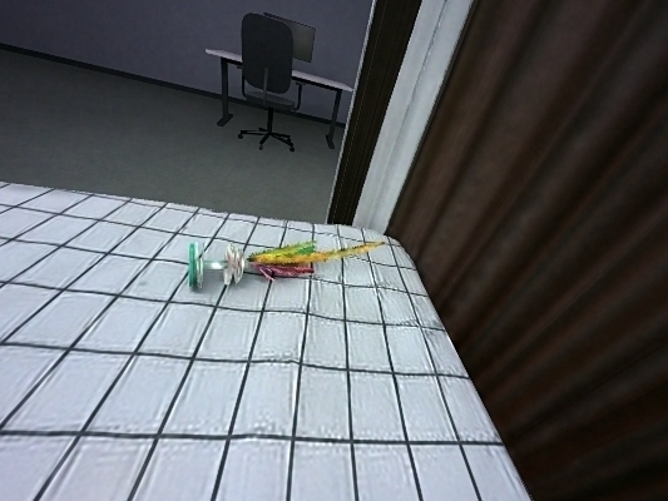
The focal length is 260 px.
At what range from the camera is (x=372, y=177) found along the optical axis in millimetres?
377

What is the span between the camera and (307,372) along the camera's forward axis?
189mm

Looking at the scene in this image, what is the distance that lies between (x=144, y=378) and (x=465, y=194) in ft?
0.990

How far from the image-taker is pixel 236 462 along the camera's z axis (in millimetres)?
142

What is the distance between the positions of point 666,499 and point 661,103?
0.253 metres

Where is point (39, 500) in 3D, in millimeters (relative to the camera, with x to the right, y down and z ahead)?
(-129, 110, 121)

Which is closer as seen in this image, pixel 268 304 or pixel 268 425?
pixel 268 425

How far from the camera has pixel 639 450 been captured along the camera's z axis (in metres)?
0.169

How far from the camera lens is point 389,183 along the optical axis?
0.366 m

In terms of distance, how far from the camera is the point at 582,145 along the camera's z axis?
6.87 inches

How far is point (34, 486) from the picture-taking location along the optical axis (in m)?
0.124

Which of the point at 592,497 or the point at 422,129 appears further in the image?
the point at 422,129

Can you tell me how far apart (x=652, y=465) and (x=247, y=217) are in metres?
0.415

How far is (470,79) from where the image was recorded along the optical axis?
25.0cm

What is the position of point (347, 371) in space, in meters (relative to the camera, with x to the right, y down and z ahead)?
(0.011, 0.092, 0.197)

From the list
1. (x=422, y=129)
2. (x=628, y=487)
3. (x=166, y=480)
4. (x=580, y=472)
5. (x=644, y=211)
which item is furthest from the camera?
(x=422, y=129)

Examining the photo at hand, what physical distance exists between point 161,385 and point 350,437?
0.122 metres
